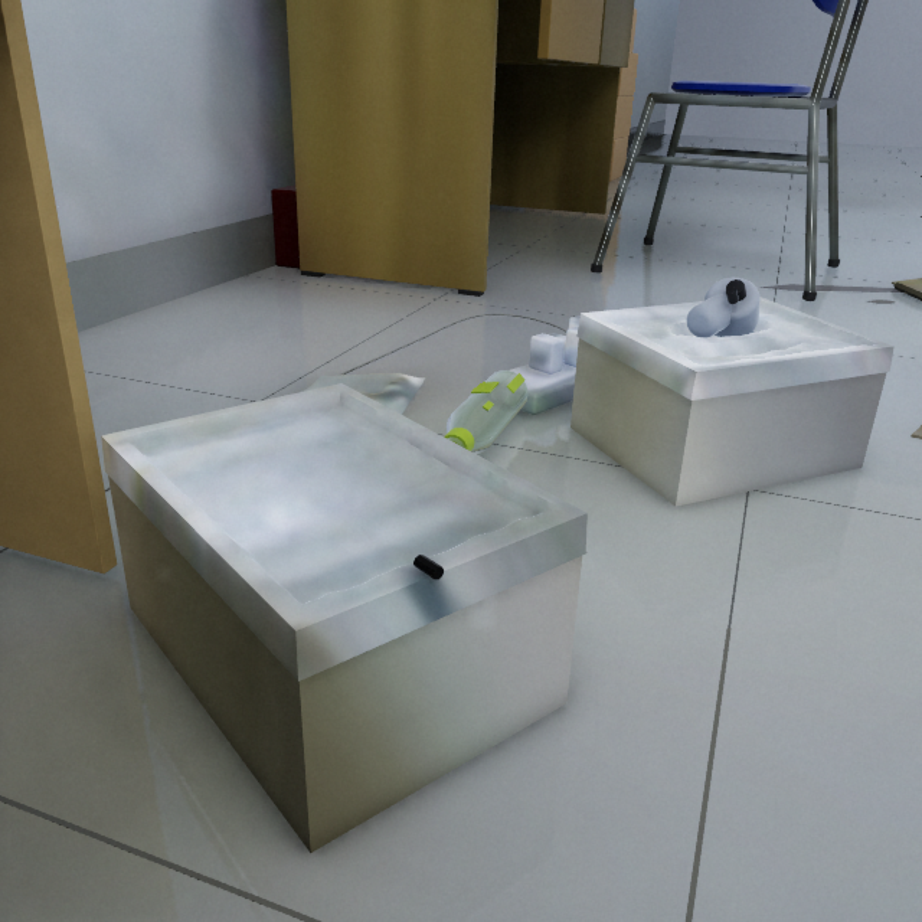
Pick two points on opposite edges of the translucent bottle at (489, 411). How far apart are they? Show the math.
True span ≈ 5.5 cm
Endpoints: (470, 396), (506, 426)
Apparent span = sqrt((506 - 470)^2 + (426 - 396)^2) = 47 px
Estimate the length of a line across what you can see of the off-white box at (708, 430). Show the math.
True span ≈ 32.5 cm
Endpoints: (572, 416), (867, 448)
Apparent span = sqrt((867 - 572)^2 + (448 - 416)^2) = 297 px
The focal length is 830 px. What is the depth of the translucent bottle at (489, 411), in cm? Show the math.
Depth = focal length * true span / apparent span = 830 * 5.5 / 47 = 97.1 cm
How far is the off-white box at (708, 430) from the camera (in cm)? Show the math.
Depth = focal length * true span / apparent span = 830 * 32.5 / 297 = 90.8 cm
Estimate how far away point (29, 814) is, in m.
0.468
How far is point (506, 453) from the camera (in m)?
0.937
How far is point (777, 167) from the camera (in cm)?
163.5
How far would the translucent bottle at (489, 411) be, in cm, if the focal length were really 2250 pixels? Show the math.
Depth = focal length * true span / apparent span = 2250 * 5.5 / 47 = 263.3 cm
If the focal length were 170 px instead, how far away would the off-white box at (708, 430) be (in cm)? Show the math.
Depth = focal length * true span / apparent span = 170 * 32.5 / 297 = 18.6 cm
